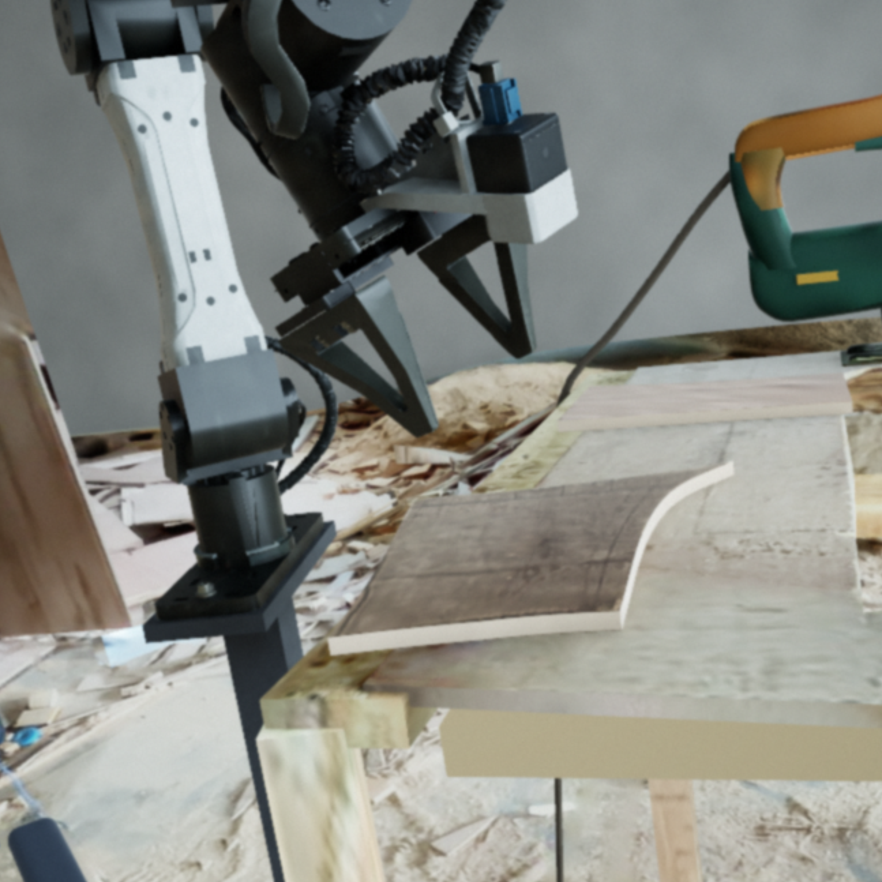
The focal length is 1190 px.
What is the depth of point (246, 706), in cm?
85.3
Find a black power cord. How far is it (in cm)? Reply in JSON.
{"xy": [573, 375], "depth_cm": 108.8}
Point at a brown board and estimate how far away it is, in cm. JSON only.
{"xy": [447, 590], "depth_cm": 55.4}
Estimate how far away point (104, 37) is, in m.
0.738
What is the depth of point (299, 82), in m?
0.477
